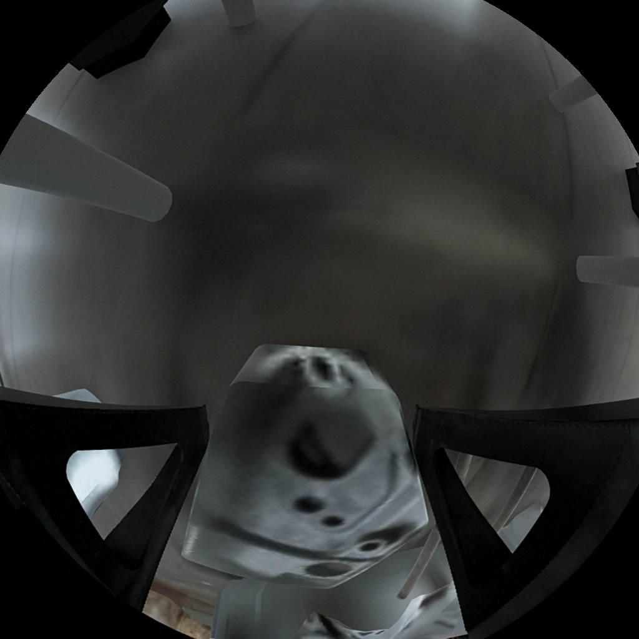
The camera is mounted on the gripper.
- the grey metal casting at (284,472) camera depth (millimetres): 59
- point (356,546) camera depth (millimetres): 70
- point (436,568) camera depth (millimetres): 93
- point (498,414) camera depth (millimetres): 39
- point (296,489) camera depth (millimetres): 61
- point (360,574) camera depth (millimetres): 101
